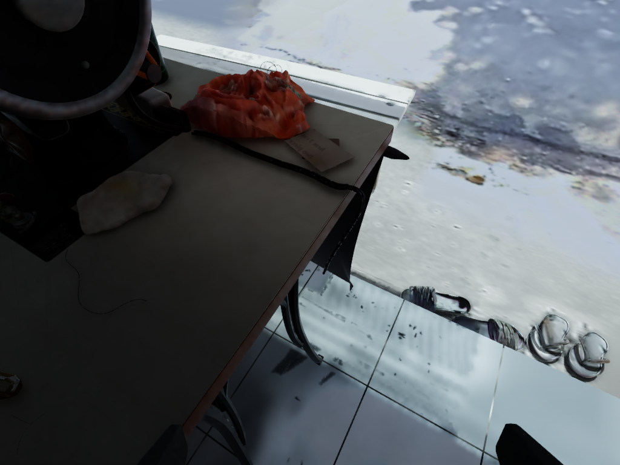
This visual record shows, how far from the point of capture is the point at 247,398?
86.1 cm

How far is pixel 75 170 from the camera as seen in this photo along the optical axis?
0.288 meters

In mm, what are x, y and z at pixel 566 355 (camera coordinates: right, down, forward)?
(803, 384, 1028)

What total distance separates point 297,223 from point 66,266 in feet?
0.553

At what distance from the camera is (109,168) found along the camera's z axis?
0.300m

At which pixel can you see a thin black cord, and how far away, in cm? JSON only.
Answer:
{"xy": [249, 153], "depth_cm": 31.1}

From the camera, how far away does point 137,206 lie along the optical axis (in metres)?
0.263

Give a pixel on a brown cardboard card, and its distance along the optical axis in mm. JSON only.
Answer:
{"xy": [315, 144], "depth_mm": 321}

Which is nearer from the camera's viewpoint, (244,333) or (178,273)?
(244,333)

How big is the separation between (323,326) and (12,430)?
0.859 meters

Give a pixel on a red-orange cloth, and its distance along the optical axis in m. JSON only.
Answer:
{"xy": [275, 92], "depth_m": 0.352}

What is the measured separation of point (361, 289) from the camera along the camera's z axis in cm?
106.9

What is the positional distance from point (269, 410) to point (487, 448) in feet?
1.761

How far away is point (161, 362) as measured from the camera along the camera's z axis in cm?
19.2

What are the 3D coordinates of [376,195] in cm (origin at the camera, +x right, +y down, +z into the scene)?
(30.5, -16.9, 149.5)

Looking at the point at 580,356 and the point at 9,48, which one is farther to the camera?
the point at 580,356

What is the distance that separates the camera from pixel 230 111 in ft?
0.999

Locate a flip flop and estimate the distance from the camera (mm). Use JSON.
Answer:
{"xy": [545, 335], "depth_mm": 1071}

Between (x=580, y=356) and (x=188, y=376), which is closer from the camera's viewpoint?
(x=188, y=376)

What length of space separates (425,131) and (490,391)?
1374 mm

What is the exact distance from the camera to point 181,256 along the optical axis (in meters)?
0.240
